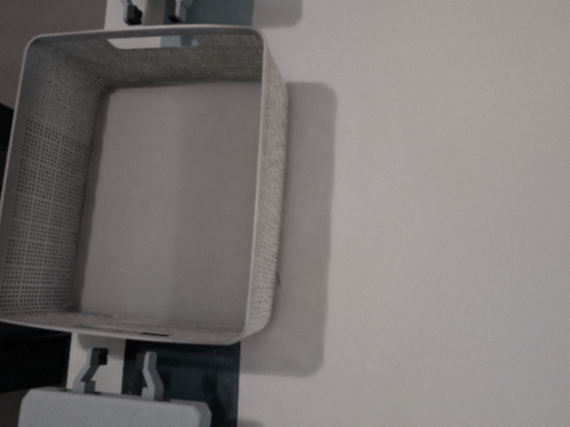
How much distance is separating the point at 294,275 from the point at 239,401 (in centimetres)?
15.9

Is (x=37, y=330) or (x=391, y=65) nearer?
(x=391, y=65)

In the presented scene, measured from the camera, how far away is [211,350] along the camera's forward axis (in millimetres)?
705

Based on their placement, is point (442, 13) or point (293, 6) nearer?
point (442, 13)

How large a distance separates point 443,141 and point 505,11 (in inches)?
6.81

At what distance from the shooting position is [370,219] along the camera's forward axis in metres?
0.687

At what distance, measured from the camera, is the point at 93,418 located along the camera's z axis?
60.0cm

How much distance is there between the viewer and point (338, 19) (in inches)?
29.23

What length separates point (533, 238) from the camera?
640 millimetres

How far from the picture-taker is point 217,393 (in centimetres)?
69.4

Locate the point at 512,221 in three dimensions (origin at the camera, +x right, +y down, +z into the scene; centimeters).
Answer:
(25.0, 0.8, 64.8)

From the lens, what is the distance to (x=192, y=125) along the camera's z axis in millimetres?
760

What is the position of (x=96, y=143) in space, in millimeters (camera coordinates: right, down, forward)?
(-250, -93, 790)

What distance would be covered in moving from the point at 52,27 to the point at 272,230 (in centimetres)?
143.9

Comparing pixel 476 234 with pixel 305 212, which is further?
pixel 305 212

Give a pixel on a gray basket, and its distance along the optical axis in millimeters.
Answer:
(157, 245), 742 millimeters

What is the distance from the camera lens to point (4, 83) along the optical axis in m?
1.797

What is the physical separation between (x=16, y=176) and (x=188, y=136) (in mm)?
207
